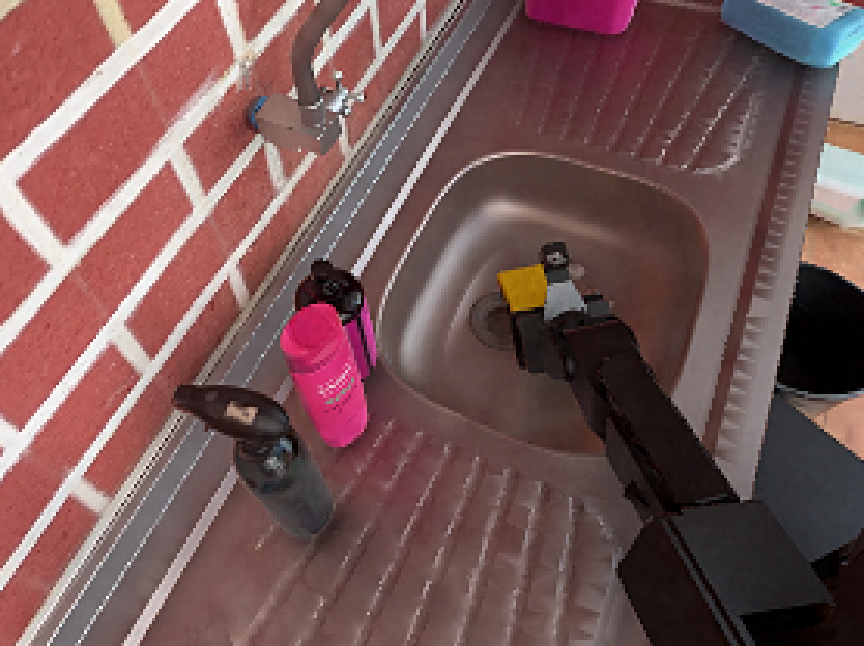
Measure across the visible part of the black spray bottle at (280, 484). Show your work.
Real size ≈ 6.0 cm
Edge pixels: (254, 499), (316, 466)
Size in the image = √((316 − 254)² + (499 − 466)²) = 70 px
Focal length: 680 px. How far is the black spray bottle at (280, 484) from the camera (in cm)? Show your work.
Distance = focal length × real size ÷ size in the image = 680 × 6.0 ÷ 70 = 58.3 cm
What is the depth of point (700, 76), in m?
0.984
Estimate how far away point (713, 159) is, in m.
0.891
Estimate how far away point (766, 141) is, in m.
0.901
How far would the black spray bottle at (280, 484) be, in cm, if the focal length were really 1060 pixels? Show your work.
Distance = focal length × real size ÷ size in the image = 1060 × 6.0 ÷ 70 = 90.9 cm
